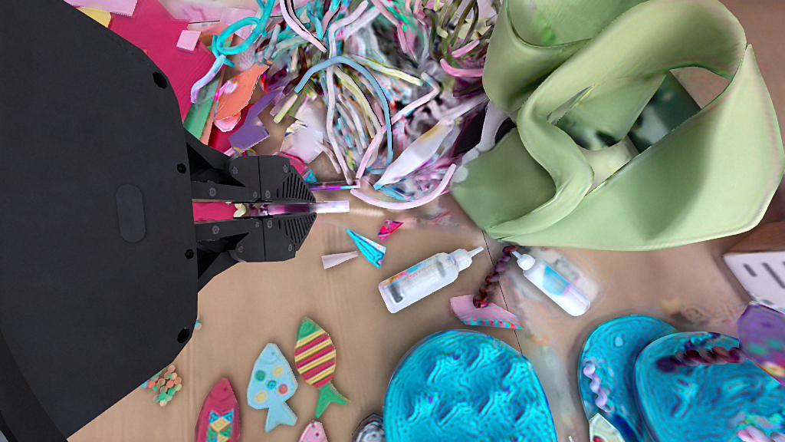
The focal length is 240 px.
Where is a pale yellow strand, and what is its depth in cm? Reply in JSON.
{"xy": [372, 64], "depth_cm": 25.7}
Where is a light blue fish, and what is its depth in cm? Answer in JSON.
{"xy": [278, 375], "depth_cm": 21.7}
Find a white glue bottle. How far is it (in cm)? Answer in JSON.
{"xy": [423, 280], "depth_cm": 22.1}
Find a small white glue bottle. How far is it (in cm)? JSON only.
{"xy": [556, 284], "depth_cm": 23.8}
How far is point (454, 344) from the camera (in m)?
0.209
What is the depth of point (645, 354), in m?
0.231
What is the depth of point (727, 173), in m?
0.140
